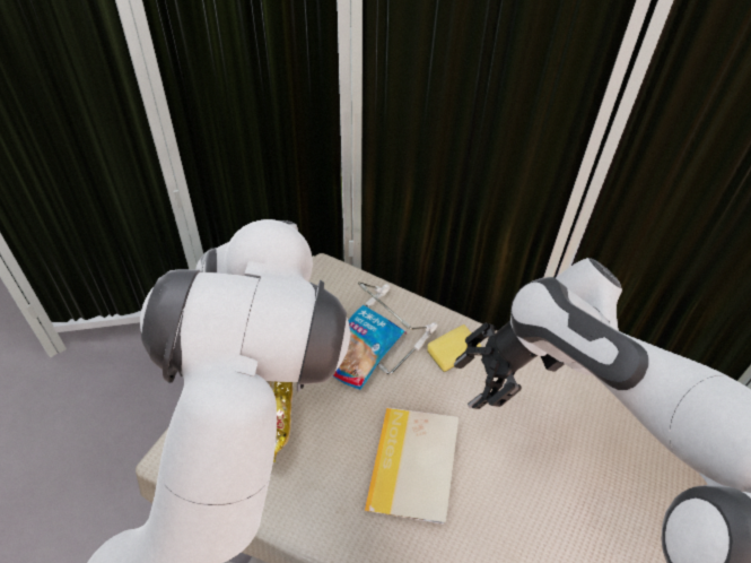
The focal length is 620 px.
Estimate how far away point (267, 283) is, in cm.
67.6
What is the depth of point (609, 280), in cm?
94.8
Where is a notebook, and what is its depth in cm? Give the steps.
Location: (429, 456)
Endpoints: (405, 517), (422, 412)
Size in pixels = √((422 - 405)² + (517 - 412)²) = 106 px
Real size ≈ 20.9 cm
Distance from the camera = focal length · real size / size in pixels = 620 · 20.9 / 106 = 122.2 cm
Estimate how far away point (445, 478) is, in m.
1.179
